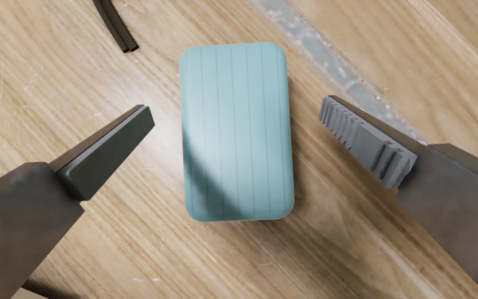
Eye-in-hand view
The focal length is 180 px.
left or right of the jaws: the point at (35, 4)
left
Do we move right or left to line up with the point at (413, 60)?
right
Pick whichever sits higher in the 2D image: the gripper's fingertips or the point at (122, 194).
the gripper's fingertips
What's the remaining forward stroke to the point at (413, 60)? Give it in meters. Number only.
0.081
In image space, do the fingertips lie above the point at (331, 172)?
yes
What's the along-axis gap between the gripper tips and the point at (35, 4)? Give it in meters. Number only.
0.121
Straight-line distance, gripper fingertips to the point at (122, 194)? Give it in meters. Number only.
0.134
